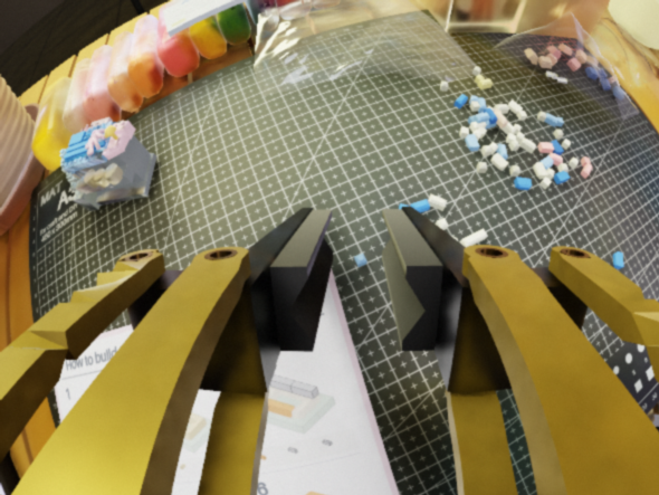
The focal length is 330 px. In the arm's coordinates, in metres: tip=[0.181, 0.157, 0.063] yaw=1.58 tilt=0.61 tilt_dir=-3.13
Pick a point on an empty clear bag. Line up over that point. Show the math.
Empty clear bag: pixel (282, 60)
Where the gripper would land: (357, 247)
Error right in the image ≈ -0.042 m
Error up in the image ≈ 0.110 m
Image right, in the arm's axes = (cos(yaw), sin(yaw)) = (cos(1.58), sin(1.58)) = (-0.009, 1.000)
Image up, in the arm's axes = (-sin(yaw), cos(yaw)) = (-1.000, -0.009)
Move = error right * image right + error up * image up = -0.042 * (-0.009, 1.000) + 0.110 * (-1.000, -0.009) = (-0.110, -0.043) m
Goal = tip + move = (0.181, 0.157) + (-0.110, -0.043) = (0.071, 0.114) m
Length of the move = sqrt((-0.110)^2 + (-0.043)^2) = 0.118 m
Already lined up (within 0.02 m)? 0.118 >= 0.02, so no
